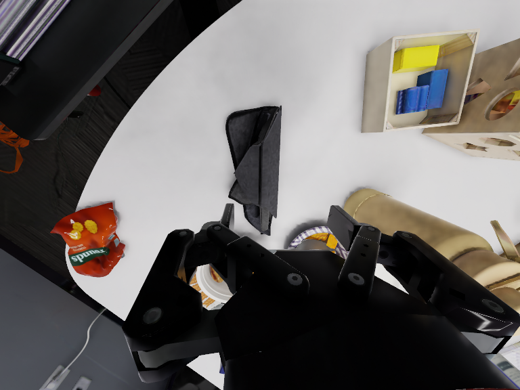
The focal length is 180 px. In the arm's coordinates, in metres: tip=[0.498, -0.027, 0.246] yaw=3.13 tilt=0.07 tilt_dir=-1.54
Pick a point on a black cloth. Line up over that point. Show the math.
Black cloth: at (261, 198)
Where the gripper would land: (265, 174)
Gap right in the image ≈ -0.005 m
Gap up in the image ≈ -0.042 m
Image right, in the arm's axes = (cos(yaw), sin(yaw)) = (cos(3.13), sin(3.13)) = (-1.000, 0.012)
Image up, in the arm's axes = (-sin(yaw), cos(yaw)) = (-0.012, -1.000)
Move = gap right × image right + gap up × image up = -0.005 × (-1.000, 0.012) + (-0.042) × (-0.012, -1.000) = (0.006, 0.042) m
Goal = tip + move = (0.498, -0.027) + (0.006, 0.042) = (0.504, 0.015) m
Distance to move = √(0.006² + 0.042²) = 0.042 m
Lined up before the move (within 0.02 m)? 0.042 ≥ 0.02, so no
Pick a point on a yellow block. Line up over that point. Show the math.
Yellow block: at (417, 61)
Where the gripper would land: (265, 174)
Gap right in the image ≈ 0.243 m
Gap up in the image ≈ 0.192 m
Image right, in the arm's axes = (cos(yaw), sin(yaw)) = (cos(3.13), sin(3.13)) = (-1.000, 0.012)
Image up, in the arm's axes = (-sin(yaw), cos(yaw)) = (-0.012, -1.000)
Move = gap right × image right + gap up × image up = 0.243 × (-1.000, 0.012) + 0.192 × (-0.012, -1.000) = (-0.245, -0.189) m
Goal = tip + move = (0.498, -0.027) + (-0.245, -0.189) = (0.253, -0.216) m
Distance to move = √((-0.245)² + (-0.189)²) = 0.309 m
Lined up before the move (within 0.02 m)? 0.309 ≥ 0.02, so no
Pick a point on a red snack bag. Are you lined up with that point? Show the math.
Red snack bag: at (95, 235)
Where the gripper would land: (265, 174)
Gap right in the image ≈ -0.324 m
Gap up in the image ≈ -0.141 m
Image right, in the arm's axes = (cos(yaw), sin(yaw)) = (cos(3.13), sin(3.13)) = (-1.000, 0.012)
Image up, in the arm's axes = (-sin(yaw), cos(yaw)) = (-0.012, -1.000)
Move = gap right × image right + gap up × image up = -0.324 × (-1.000, 0.012) + (-0.141) × (-0.012, -1.000) = (0.326, 0.137) m
Goal = tip + move = (0.498, -0.027) + (0.326, 0.137) = (0.824, 0.110) m
Distance to move = √(0.326² + 0.137²) = 0.354 m
Lined up (within 0.02 m)? 0.354 ≥ 0.02, so no
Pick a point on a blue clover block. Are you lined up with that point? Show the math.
Blue clover block: at (406, 100)
Where the gripper would land: (265, 174)
Gap right in the image ≈ 0.241 m
Gap up in the image ≈ 0.135 m
Image right, in the arm's axes = (cos(yaw), sin(yaw)) = (cos(3.13), sin(3.13)) = (-1.000, 0.012)
Image up, in the arm's axes = (-sin(yaw), cos(yaw)) = (-0.012, -1.000)
Move = gap right × image right + gap up × image up = 0.241 × (-1.000, 0.012) + 0.135 × (-0.012, -1.000) = (-0.243, -0.132) m
Goal = tip + move = (0.498, -0.027) + (-0.243, -0.132) = (0.255, -0.159) m
Distance to move = √((-0.243)² + (-0.132)²) = 0.277 m
Lined up (within 0.02 m)? 0.277 ≥ 0.02, so no
